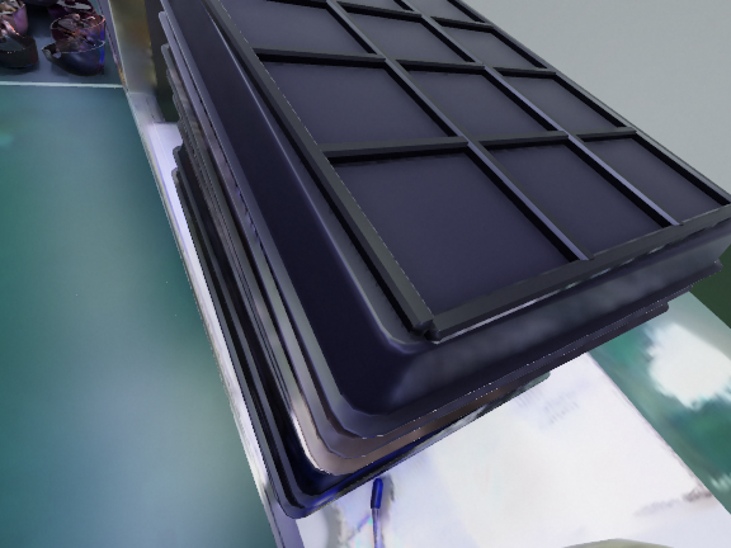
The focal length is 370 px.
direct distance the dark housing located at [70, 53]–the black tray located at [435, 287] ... 0.800 m
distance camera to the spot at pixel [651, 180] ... 0.224 m
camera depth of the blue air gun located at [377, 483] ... 0.355 m
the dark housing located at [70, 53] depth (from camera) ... 0.622 m
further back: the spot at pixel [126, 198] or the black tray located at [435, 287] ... the spot at pixel [126, 198]
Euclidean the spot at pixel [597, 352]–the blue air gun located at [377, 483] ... 0.423 m
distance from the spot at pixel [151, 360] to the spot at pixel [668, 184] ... 0.471 m
